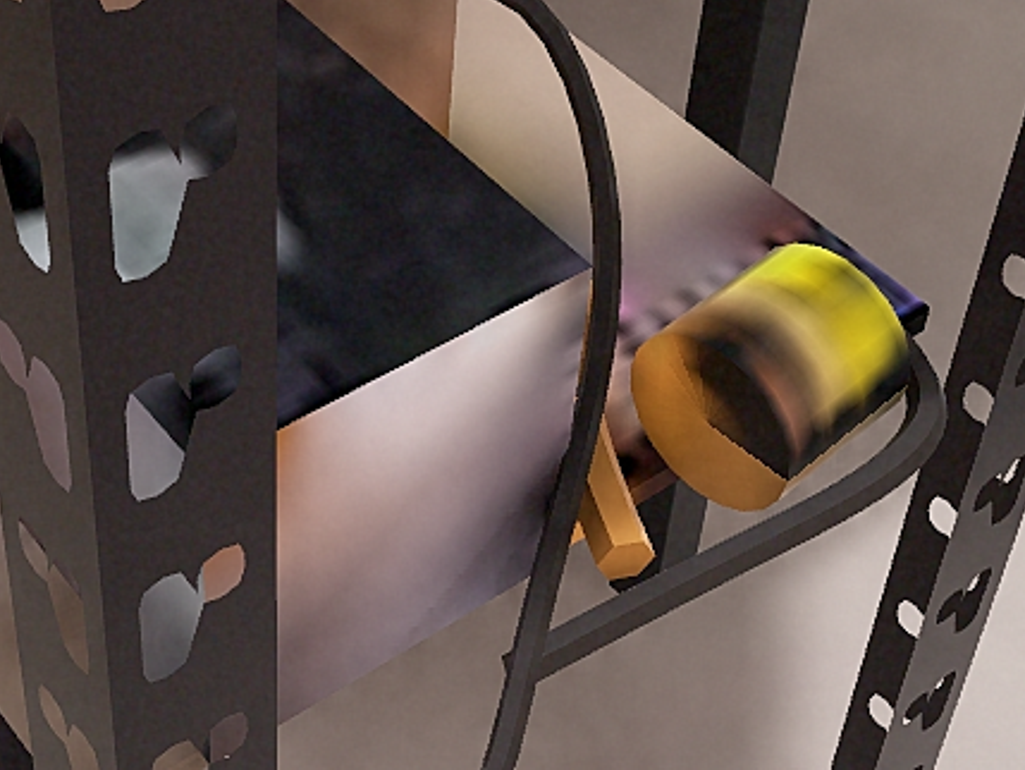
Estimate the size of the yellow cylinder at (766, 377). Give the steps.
Physical span: about 6.8 cm
Edge pixels: (663, 458), (878, 291)
Span in pixels = sqrt((878 - 663)^2 + (458 - 291)^2) = 272 px
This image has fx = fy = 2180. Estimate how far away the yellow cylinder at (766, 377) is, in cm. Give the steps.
Distance from the camera = focal length * physical span / span in pixels = 2180 * 6.8 / 272 = 54.5 cm
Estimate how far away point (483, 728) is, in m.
1.046
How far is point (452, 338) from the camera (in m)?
0.449
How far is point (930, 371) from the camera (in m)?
0.549
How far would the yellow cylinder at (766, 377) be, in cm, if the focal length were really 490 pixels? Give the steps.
Distance from the camera = focal length * physical span / span in pixels = 490 * 6.8 / 272 = 12.2 cm
